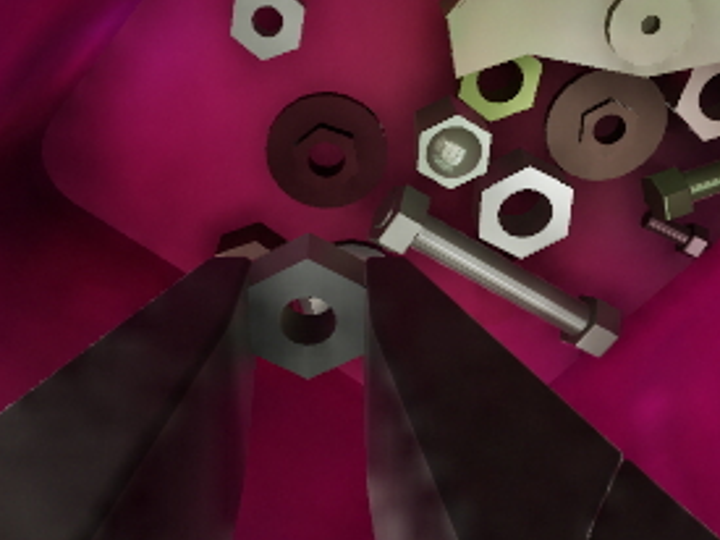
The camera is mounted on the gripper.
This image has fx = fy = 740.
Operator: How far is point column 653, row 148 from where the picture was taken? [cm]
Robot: ~13.8 centimetres
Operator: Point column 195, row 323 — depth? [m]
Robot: ~0.056 metres
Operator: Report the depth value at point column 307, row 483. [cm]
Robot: ~14.3 centimetres
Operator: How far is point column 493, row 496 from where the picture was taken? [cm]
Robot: ~3.8 centimetres
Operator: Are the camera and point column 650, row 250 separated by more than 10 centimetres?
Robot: Yes
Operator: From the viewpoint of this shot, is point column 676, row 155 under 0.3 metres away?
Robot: Yes
